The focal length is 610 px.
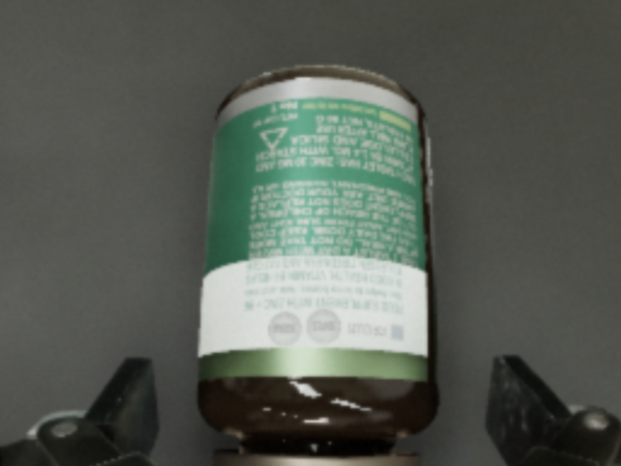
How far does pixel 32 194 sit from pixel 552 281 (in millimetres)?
188

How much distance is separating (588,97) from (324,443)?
7.07 inches

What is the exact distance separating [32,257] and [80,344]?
0.04 m

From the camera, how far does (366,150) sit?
0.15 m

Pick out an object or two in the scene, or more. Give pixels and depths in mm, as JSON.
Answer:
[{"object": "supplement bottle", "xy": [308, 141], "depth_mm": 145}]

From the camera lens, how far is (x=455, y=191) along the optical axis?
0.21 metres

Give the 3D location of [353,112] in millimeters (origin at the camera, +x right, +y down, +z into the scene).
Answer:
(11, -30, 149)

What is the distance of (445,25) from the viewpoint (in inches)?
9.31

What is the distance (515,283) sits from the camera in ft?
0.66

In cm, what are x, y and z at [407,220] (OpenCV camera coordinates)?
(2.3, -0.3, 14.7)

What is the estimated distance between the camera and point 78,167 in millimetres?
210

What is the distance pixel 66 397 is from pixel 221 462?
75 millimetres

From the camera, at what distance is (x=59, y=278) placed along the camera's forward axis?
19.6cm

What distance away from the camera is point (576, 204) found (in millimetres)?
213

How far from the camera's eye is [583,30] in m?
0.24
